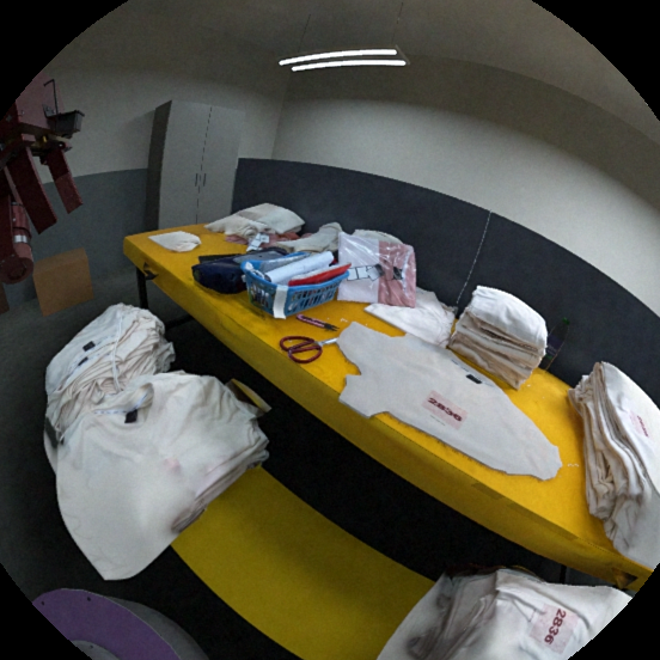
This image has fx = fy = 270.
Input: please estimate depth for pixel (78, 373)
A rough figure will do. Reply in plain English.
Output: Around 0.50 m.
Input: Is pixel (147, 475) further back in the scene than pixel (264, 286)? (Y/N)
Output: N
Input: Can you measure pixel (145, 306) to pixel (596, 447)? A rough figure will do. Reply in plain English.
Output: That's roughly 1.94 m.
